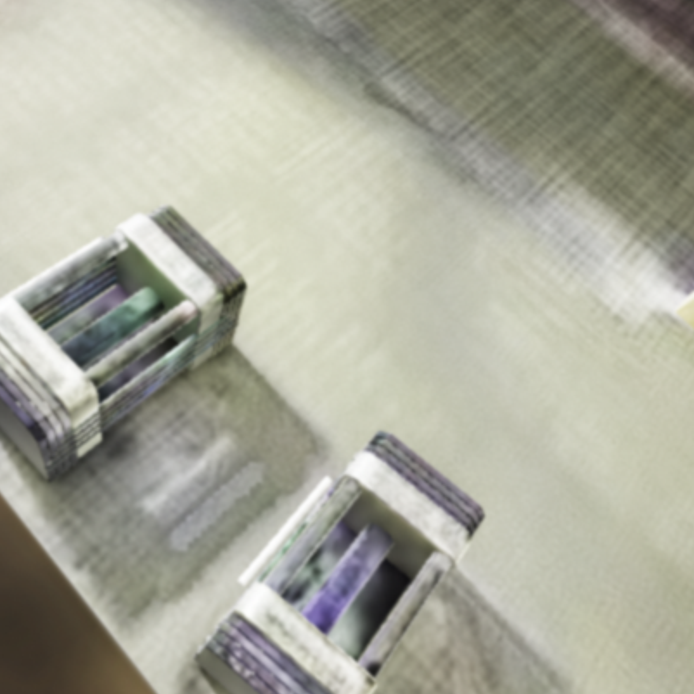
the point at (x=9, y=160) depth: 38.8 inches.
the point at (x=68, y=296) depth: 32.5 inches.
the point at (x=220, y=210) depth: 40.9 inches.
the point at (x=397, y=655) depth: 32.7 inches.
